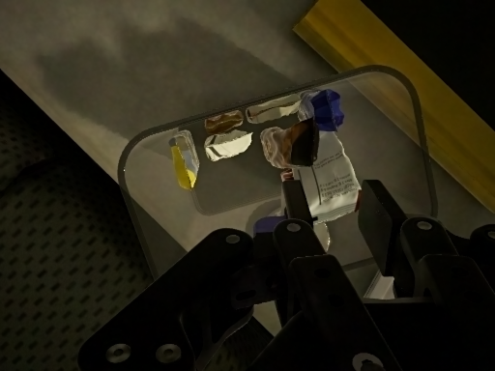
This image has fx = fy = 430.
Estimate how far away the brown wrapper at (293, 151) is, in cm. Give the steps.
True size ~ 2.8 cm
Edges: (288, 128), (298, 168)
Size in the image = sqrt((298 - 288)**2 + (168 - 128)**2) = 41 px
Distance from the camera = focal length * true size / size in the image = 430 * 2.8 / 41 = 29.4 cm
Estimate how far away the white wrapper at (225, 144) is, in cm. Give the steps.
True size ~ 3.2 cm
Edges: (204, 150), (251, 138)
Size in the image = sqrt((251 - 204)**2 + (150 - 138)**2) = 49 px
Distance from the camera = focal length * true size / size in the image = 430 * 3.2 / 49 = 28.1 cm
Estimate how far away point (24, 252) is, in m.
0.445
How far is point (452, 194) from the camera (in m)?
0.394
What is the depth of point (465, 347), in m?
0.079
